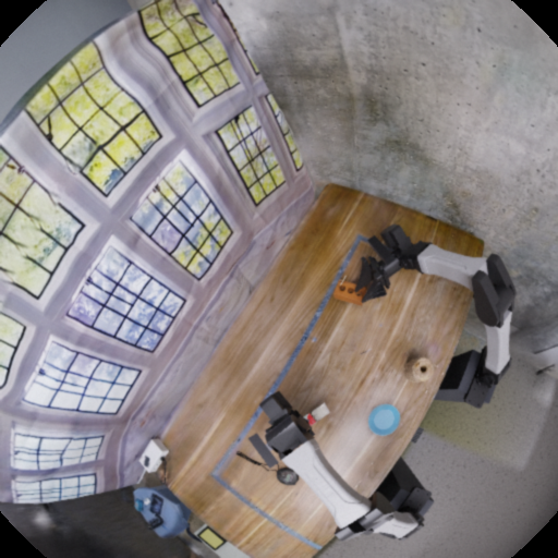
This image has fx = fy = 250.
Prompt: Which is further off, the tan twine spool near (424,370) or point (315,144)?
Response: Between point (315,144) and the tan twine spool near (424,370), the one that lies farther from the camera is point (315,144).

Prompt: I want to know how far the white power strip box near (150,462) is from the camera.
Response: The white power strip box near (150,462) is at a depth of 69.2 centimetres.

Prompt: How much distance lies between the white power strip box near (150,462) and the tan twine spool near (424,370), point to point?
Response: distance from the white power strip box near (150,462) to the tan twine spool near (424,370) is roughly 101.4 centimetres

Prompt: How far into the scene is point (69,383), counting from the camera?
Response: The distance from the camera to point (69,383) is 39.1 centimetres.

